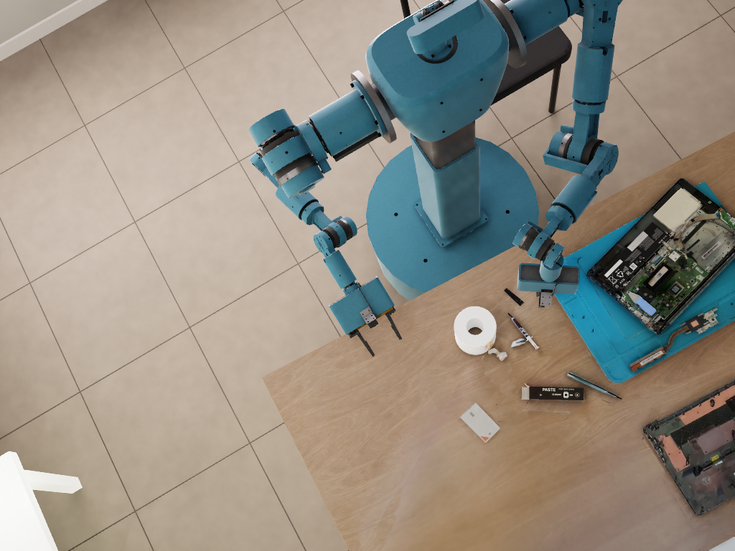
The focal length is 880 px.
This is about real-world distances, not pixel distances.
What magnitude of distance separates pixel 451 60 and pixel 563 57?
3.414ft

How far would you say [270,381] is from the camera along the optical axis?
228.2 centimetres

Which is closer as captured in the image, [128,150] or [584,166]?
[584,166]

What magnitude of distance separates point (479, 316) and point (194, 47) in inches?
74.88

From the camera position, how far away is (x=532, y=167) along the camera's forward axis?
3.149 metres

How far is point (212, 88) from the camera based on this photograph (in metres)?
3.404

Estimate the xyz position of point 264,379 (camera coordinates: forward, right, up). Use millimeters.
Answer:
(2285, -269, -272)

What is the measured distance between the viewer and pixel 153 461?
3.018 metres

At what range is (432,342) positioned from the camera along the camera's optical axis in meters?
2.261

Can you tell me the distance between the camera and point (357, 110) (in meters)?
1.900

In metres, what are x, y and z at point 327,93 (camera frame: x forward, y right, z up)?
(3.335, -0.152, 0.692)

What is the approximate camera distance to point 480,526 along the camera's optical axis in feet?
6.952

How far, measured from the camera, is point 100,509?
299.4 centimetres

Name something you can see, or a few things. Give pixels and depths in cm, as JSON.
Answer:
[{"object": "white card", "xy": [479, 420], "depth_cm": 218.8}, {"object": "laptop heatsink", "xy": [695, 322], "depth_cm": 218.5}]

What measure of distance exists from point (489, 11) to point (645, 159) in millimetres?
1441

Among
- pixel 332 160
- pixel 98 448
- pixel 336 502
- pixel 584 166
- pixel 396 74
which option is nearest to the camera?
pixel 396 74

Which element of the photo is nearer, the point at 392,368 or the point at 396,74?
the point at 396,74

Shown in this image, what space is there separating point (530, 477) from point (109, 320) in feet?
5.672
